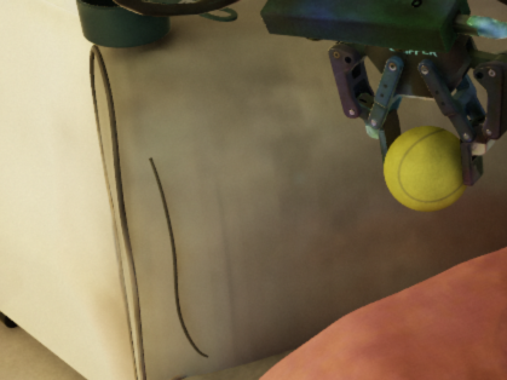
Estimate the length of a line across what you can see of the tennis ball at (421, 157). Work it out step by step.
True size ~ 6.4 cm
Opposite edges: (417, 127), (430, 211)
Size in pixels = sqrt((430 - 417)**2 + (211 - 127)**2) = 85 px
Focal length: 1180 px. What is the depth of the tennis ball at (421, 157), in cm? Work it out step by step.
Distance from the camera = focal length * true size / size in pixels = 1180 * 6.4 / 85 = 88.8 cm
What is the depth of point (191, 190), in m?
1.05
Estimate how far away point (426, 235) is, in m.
1.10
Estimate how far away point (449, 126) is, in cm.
106.3
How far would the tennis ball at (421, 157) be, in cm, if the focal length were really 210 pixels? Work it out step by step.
Distance from the camera = focal length * true size / size in pixels = 210 * 6.4 / 85 = 15.8 cm
